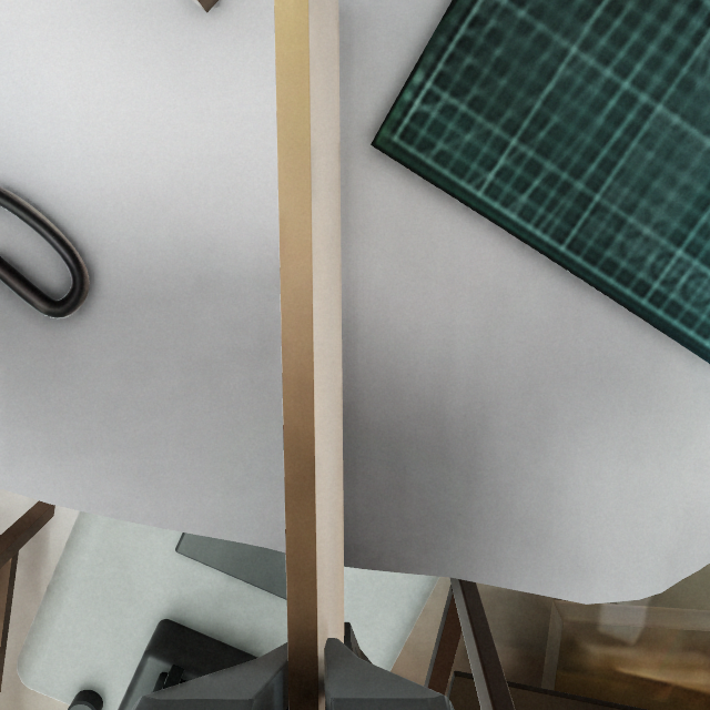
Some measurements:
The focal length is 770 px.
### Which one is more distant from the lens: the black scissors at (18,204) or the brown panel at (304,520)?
The black scissors is further.

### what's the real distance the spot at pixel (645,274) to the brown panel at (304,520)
Around 29.6 cm.

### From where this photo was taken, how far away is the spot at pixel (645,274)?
Close to 38.6 cm.

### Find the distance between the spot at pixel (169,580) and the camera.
It's roughly 99.8 cm from the lens.

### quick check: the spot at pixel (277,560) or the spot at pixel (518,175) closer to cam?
The spot at pixel (518,175), I think.

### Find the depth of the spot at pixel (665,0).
I'd say 36.1 cm.

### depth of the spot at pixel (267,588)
About 99.1 cm from the camera.

